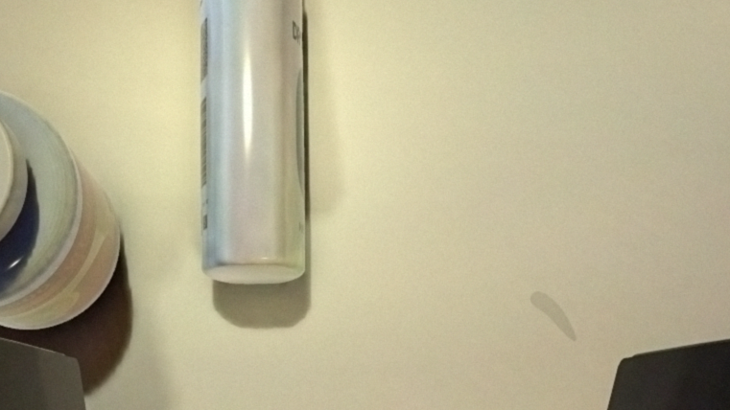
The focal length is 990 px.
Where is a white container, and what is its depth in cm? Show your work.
Position in the image: (240, 23)
Edges: (200, 112), (304, 111)
Size in the image = √((304 − 200)² + (112 − 111)²) = 104 px
Actual size ≈ 3.0 cm
Depth = focal length × actual size ÷ size in the image = 990 × 3.0 ÷ 104 = 28.6 cm
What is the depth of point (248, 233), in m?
0.27
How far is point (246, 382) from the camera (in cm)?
30.7
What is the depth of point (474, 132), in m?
0.32
